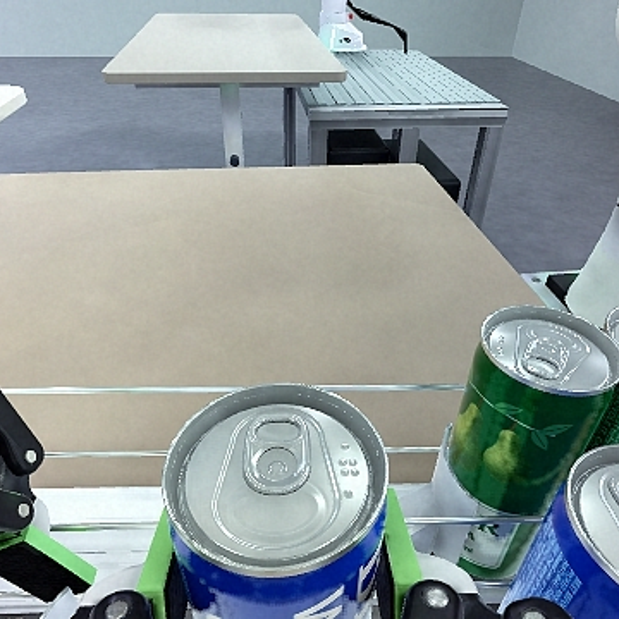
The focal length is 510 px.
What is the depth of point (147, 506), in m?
0.284
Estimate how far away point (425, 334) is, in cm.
43.0
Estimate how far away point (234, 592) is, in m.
0.102
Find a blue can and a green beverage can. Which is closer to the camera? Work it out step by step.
Blue can: at (251, 513), depth ≈ 11.0 cm
Green beverage can: at (556, 368), depth ≈ 19.0 cm
Compare the depths: 11.0 < 19.0
Answer: blue can
